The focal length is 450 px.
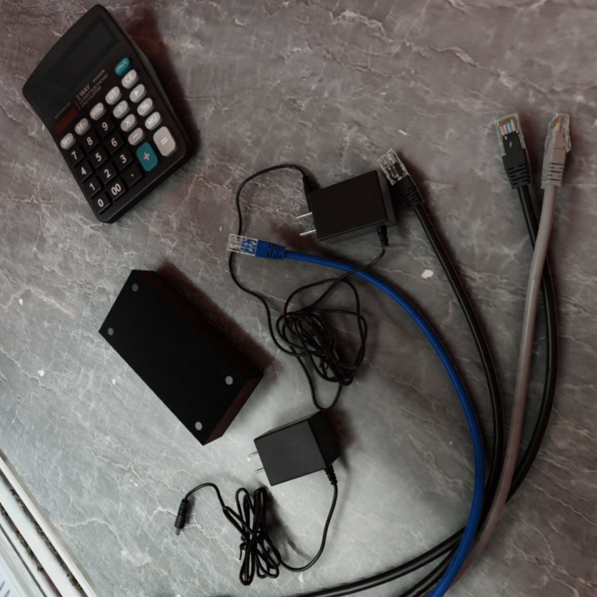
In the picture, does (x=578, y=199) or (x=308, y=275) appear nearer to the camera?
(x=578, y=199)

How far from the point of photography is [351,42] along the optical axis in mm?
317

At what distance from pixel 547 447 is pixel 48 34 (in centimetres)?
57.4

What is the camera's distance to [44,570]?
1.565ft

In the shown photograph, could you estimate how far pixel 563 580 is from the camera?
0.869ft

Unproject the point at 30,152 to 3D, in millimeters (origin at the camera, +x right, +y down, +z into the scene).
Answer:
(-279, -153, 470)

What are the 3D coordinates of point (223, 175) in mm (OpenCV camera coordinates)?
(-61, -101, 366)

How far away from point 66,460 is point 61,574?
0.384 ft

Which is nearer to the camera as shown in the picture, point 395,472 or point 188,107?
point 395,472

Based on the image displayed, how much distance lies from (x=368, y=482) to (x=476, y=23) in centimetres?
31.5

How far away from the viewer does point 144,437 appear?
40.6cm

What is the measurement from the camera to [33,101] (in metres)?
0.41

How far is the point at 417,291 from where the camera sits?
0.984 ft

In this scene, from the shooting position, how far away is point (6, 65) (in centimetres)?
48.5

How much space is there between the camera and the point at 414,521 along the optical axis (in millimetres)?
303

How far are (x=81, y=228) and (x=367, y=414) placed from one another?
1.067 ft
